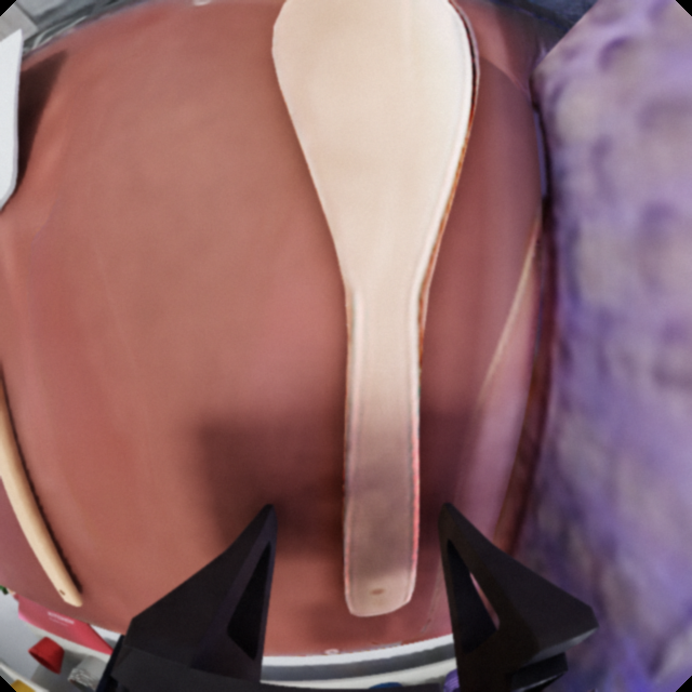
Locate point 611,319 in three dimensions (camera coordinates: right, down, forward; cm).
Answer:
(7.9, -0.8, 7.6)

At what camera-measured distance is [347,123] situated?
93 mm

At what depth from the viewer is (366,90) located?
0.090 metres

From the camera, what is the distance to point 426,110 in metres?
0.094

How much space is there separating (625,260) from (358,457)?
10.9cm

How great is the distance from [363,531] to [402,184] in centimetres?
12.9

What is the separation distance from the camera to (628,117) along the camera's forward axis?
0.054m

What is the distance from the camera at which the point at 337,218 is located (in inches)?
3.95

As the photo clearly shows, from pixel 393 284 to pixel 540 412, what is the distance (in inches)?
3.09

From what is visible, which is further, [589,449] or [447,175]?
[447,175]

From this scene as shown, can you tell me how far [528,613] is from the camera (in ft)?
0.169

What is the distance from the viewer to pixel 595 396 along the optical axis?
8.2 centimetres

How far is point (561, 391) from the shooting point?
0.101 metres

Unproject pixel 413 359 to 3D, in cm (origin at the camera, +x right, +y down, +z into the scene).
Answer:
(2.3, 0.5, 10.9)

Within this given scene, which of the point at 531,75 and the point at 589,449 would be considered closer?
the point at 589,449

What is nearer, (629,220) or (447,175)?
(629,220)

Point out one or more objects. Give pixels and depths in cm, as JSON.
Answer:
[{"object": "wooden rice paddle", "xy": [366, 122], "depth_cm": 9.3}]

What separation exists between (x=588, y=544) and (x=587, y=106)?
145 millimetres
